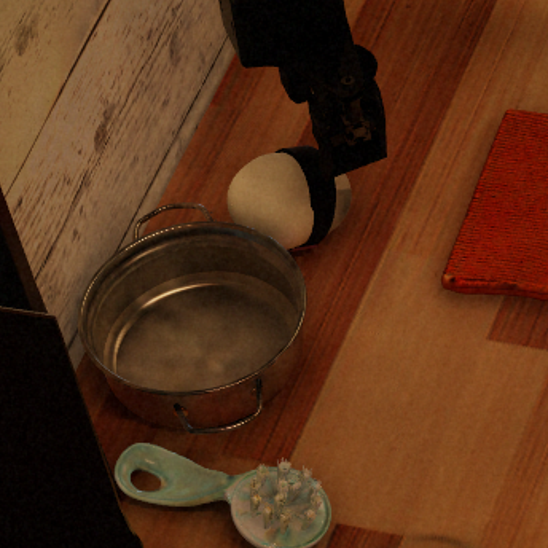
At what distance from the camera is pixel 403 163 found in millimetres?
1682

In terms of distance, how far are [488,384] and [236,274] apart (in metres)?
0.125

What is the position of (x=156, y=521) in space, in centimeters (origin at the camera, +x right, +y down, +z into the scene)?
(-4.7, 10.0, 156.6)

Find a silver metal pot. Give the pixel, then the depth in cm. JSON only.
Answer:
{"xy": [195, 317], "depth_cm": 163.6}

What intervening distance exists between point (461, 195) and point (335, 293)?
0.074m

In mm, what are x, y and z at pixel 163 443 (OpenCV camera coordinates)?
(-45, 70, 1594)

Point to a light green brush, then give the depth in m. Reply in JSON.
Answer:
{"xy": [281, 516], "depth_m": 1.526}

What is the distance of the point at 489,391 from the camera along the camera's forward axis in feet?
5.203

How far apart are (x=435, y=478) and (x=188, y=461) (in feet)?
0.333

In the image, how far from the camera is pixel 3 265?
4.828 ft

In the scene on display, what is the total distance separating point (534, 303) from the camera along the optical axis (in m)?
1.615

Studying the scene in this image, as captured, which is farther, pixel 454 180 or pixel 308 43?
pixel 454 180

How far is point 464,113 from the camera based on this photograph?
1.697 metres

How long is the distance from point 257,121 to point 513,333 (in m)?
0.177

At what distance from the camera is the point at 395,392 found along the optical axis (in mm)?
1593

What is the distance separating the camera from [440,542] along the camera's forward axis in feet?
5.039

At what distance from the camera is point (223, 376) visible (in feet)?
5.284
